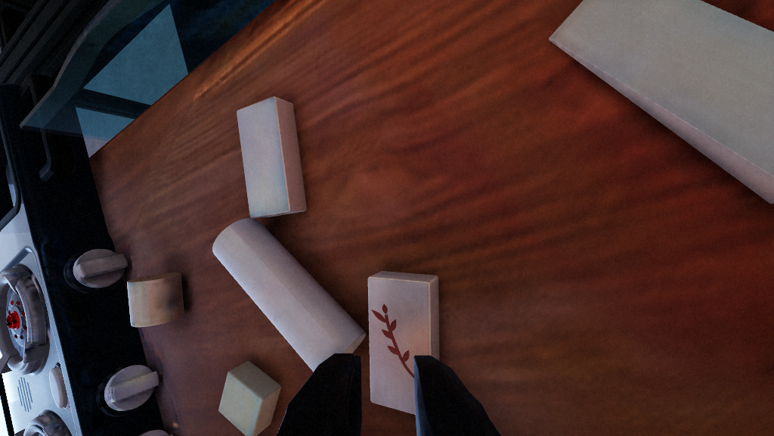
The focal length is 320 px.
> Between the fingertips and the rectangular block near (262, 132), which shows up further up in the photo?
In the photo, the rectangular block near (262, 132) appears further up.
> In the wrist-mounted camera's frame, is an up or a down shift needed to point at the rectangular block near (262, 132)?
Up, in the image.
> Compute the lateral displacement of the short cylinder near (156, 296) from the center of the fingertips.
From here, 0.150 meters left.
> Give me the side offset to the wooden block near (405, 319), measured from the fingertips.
Maybe 0.008 meters right.
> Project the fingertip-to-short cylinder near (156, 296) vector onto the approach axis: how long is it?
0.091 meters or so.
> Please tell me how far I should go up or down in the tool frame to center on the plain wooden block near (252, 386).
The gripper should go 0.038 meters down.
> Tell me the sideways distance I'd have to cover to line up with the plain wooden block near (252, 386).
Best guess: 0.079 meters left.
